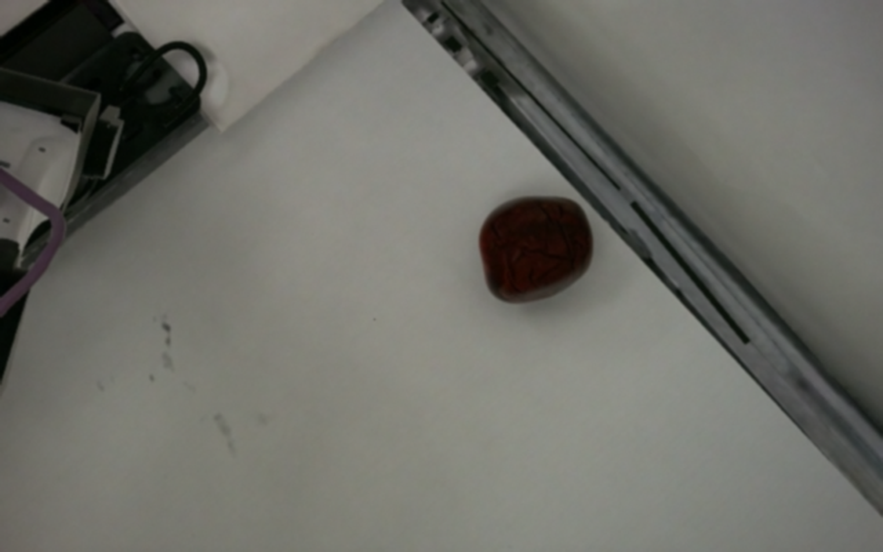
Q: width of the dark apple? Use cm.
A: My estimate is 7 cm.
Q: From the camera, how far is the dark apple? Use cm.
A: 212 cm or so.
